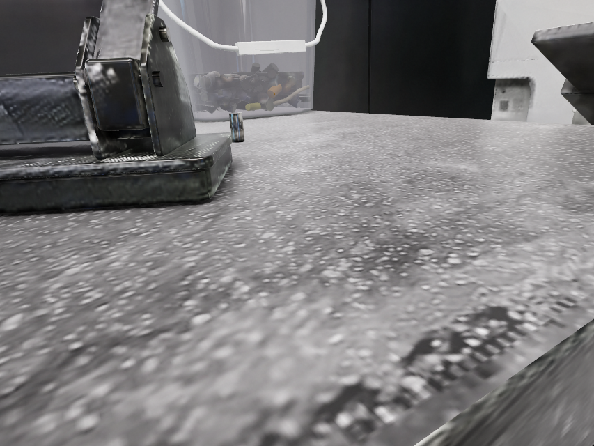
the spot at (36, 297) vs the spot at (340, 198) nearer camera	The spot at (36, 297).
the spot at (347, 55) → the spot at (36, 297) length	77.2cm.
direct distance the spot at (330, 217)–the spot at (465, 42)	98.7cm.
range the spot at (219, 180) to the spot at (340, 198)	5.0cm.
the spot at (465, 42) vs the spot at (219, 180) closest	The spot at (219, 180).
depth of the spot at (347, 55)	75.6cm.
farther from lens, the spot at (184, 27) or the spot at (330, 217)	The spot at (184, 27).
